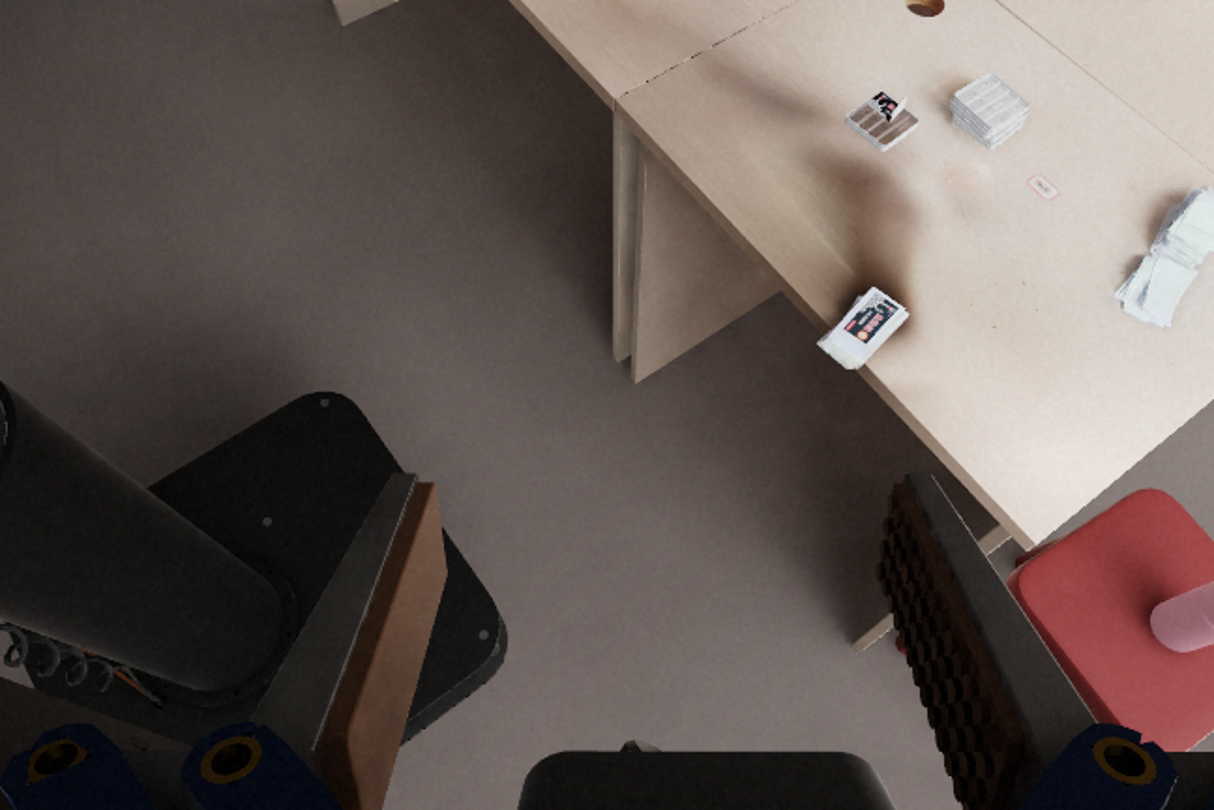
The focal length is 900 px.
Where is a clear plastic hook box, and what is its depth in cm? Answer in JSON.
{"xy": [875, 126], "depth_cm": 109.1}
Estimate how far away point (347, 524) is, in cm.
124.5
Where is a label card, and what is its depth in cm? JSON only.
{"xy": [864, 315], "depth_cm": 96.2}
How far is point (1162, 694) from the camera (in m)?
1.110
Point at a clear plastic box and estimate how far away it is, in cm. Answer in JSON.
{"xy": [999, 109], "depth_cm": 106.7}
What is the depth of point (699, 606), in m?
1.592
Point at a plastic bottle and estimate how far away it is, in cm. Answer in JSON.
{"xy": [1201, 612], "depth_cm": 104.2}
